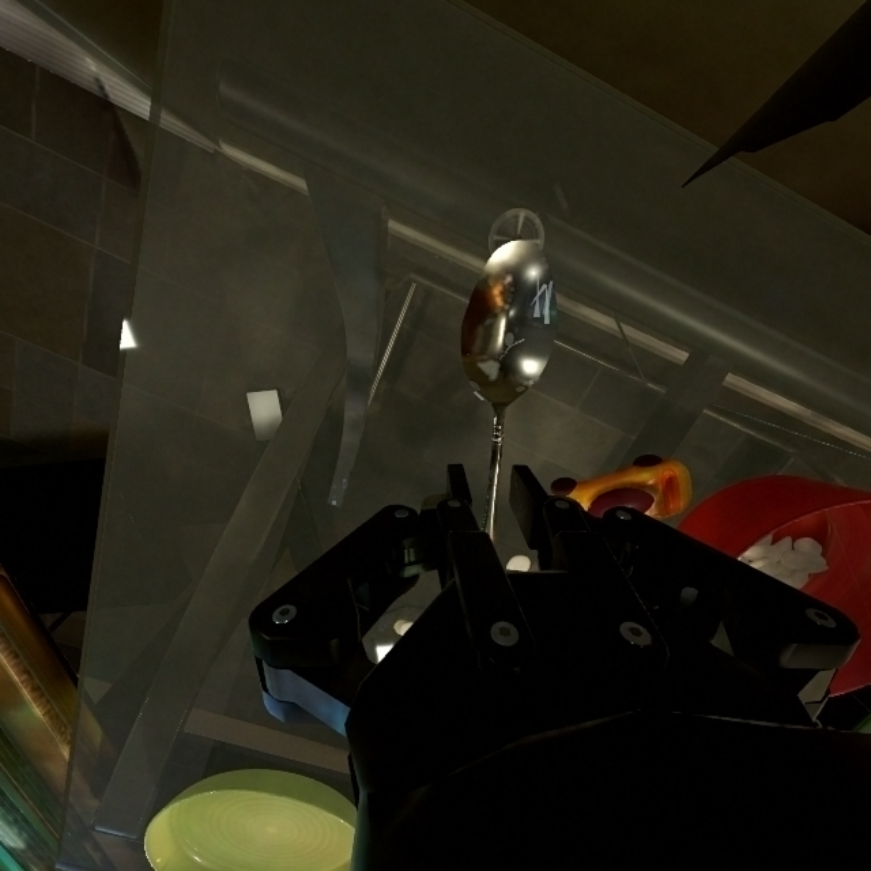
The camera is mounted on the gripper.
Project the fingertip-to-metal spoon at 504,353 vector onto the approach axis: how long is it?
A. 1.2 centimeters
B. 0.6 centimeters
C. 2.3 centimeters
C. 2.3 centimeters
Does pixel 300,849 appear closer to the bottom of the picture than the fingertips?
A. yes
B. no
A. yes
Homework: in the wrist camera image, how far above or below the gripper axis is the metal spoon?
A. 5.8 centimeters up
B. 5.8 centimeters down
A. 5.8 centimeters up
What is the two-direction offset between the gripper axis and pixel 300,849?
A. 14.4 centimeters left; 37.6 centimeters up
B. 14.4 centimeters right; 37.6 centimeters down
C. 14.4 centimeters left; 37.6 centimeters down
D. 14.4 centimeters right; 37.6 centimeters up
C. 14.4 centimeters left; 37.6 centimeters down
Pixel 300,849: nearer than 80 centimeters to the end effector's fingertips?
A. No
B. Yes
B. Yes
